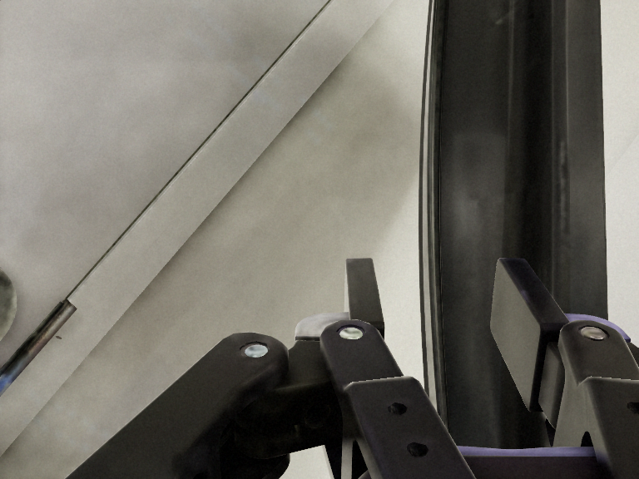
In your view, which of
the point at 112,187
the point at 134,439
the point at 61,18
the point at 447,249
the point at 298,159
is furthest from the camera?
the point at 298,159

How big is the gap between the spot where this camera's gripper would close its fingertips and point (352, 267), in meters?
0.03

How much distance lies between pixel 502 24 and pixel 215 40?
0.31 m

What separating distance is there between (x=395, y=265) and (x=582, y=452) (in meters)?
0.71

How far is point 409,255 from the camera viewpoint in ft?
2.67

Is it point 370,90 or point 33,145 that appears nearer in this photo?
point 33,145

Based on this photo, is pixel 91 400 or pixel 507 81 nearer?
pixel 507 81

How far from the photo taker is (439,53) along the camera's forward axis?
24.8cm

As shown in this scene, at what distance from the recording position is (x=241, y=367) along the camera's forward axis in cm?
11.4

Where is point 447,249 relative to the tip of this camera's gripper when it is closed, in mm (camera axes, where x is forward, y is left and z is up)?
(64, -17, 10)

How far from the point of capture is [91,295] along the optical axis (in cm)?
52.9

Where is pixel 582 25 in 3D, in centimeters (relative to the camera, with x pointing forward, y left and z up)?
(21.1, -8.6, 7.0)

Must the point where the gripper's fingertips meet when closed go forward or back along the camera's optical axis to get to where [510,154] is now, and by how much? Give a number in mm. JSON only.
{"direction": "forward", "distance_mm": 72}

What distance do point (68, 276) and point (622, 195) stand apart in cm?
89.4

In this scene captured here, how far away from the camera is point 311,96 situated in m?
0.61

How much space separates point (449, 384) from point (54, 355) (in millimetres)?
407

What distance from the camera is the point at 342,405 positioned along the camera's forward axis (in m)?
0.11

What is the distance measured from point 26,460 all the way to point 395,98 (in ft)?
1.63

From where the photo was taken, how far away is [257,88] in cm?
55.6

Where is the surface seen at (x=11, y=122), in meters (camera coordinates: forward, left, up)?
(0.440, 0.210, 0.079)

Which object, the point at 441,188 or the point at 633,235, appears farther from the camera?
the point at 633,235

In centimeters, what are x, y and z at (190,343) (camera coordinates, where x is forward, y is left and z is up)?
(63.4, 12.7, -10.2)

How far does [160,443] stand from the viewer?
9.5cm

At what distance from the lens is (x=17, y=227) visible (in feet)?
1.54

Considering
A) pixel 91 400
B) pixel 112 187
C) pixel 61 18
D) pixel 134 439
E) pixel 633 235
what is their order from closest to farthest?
pixel 134 439
pixel 61 18
pixel 112 187
pixel 91 400
pixel 633 235

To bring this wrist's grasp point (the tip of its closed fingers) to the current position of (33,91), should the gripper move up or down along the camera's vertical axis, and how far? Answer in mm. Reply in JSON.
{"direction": "up", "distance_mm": 115}

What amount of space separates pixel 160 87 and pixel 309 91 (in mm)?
149
